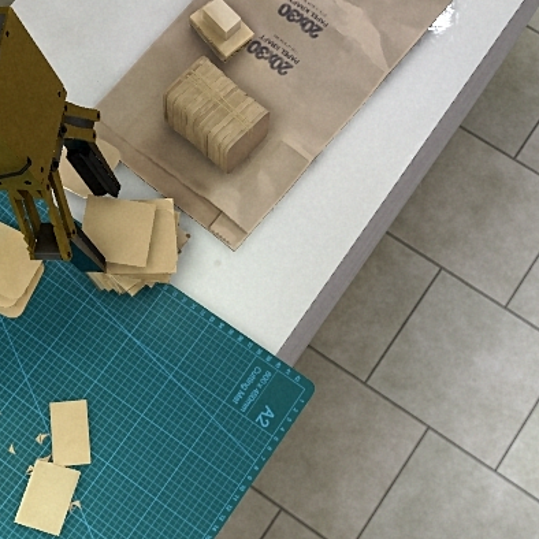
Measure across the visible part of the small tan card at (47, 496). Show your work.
True size ≈ 5.5 cm
Endpoints: (36, 529), (58, 465)
Size in the image = √((58 − 36)² + (529 − 465)²) = 68 px
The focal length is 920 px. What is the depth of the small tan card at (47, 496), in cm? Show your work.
Depth = focal length × true size / size in the image = 920 × 5.5 / 68 = 74.4 cm
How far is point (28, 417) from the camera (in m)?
0.790
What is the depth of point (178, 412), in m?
0.790
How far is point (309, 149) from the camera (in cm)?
85.3
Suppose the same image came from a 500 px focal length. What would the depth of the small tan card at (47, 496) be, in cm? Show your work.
Depth = focal length × true size / size in the image = 500 × 5.5 / 68 = 40.4 cm
